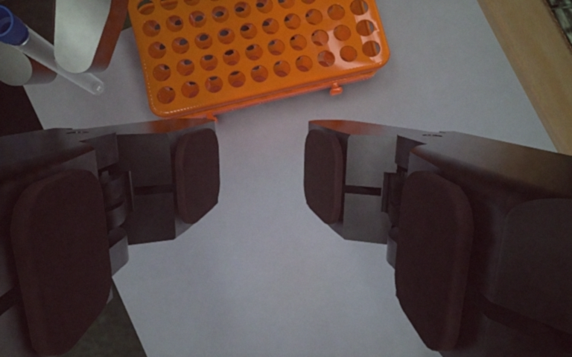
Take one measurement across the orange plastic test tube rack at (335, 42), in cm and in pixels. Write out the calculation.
Actual size ~ 23.6 cm
Opposite edges: (140, 61), (388, 61)
Apparent size = 388 - 140 = 248 px
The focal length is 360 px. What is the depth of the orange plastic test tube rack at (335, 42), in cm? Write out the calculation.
Depth = focal length * actual size / apparent size = 360 * 23.6 / 248 = 34.3 cm
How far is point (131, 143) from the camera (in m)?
0.100
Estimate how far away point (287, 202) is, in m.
0.383
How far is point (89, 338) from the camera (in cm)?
91.2
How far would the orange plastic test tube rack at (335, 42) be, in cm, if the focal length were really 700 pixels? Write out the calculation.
Depth = focal length * actual size / apparent size = 700 * 23.6 / 248 = 66.6 cm
